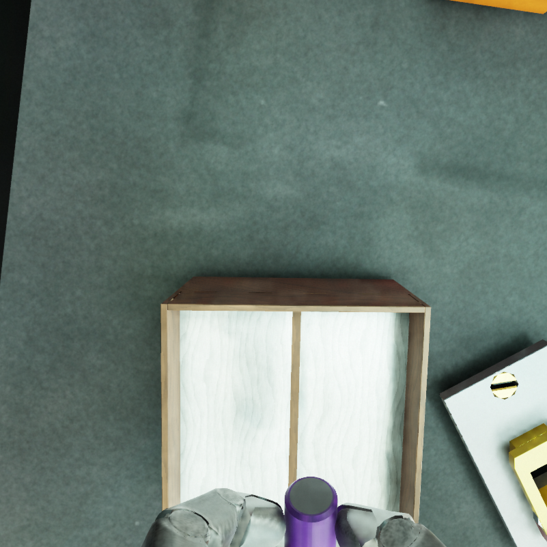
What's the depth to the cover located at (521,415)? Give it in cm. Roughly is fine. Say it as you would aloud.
twenty-four centimetres

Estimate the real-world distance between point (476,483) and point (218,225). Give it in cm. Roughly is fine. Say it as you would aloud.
twenty-four centimetres

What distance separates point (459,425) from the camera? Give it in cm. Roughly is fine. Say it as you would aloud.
twenty-four centimetres

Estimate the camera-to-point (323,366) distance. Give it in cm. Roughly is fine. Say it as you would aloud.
twenty-one centimetres

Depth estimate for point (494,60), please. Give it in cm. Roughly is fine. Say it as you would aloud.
twenty-two centimetres

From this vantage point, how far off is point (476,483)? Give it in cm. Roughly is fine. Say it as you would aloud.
twenty-seven centimetres

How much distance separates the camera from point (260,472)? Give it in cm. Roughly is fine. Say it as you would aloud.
twenty-two centimetres

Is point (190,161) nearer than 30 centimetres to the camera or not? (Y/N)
Y

